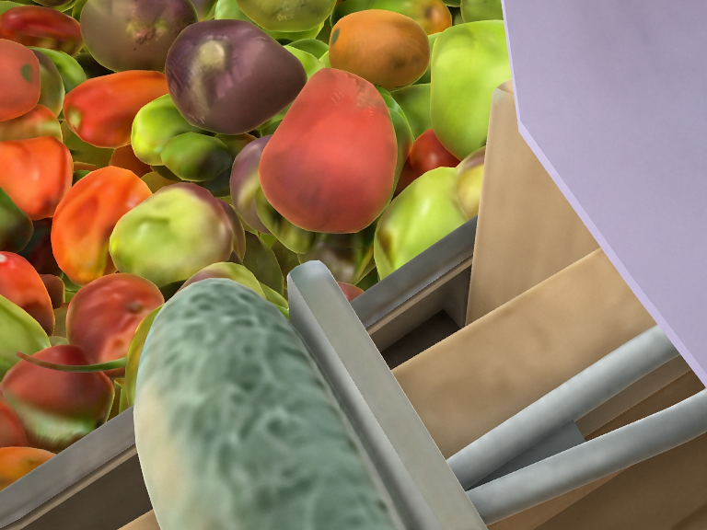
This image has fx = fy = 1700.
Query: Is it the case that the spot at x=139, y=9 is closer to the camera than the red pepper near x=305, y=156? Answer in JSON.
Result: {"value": false}
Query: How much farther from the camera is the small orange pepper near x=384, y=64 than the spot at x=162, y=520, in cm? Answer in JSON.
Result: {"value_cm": 34.1}
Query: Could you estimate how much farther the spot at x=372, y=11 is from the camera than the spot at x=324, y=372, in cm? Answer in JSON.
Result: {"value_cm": 33.6}
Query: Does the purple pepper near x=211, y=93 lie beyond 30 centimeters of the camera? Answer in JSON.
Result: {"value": true}
